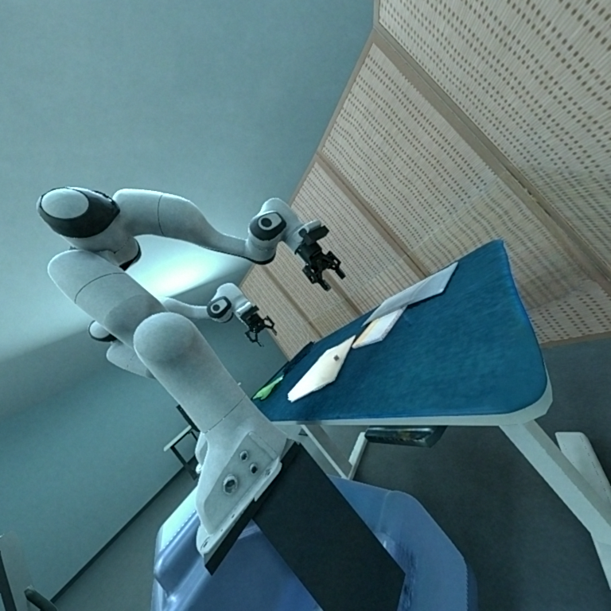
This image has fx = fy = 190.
The camera is separated from the spot at (x=106, y=278) by 40.8 cm.
Measured from the camera, the grey pouch near (x=426, y=291) is 63.0 cm away.
Along the optical axis, the beige notebook near (x=317, y=377) is offset behind the spot at (x=465, y=387) by 44.8 cm.
